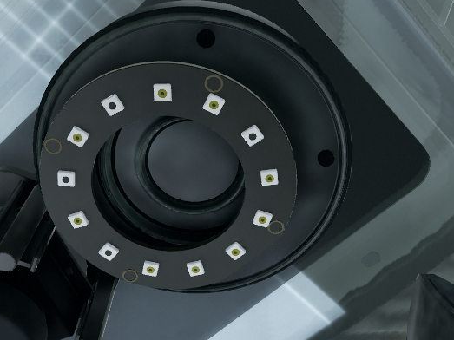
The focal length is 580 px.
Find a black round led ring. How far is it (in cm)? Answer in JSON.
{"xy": [199, 100], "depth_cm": 12.0}
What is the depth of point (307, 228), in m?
0.142
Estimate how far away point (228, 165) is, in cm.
13.7
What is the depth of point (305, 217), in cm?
14.0
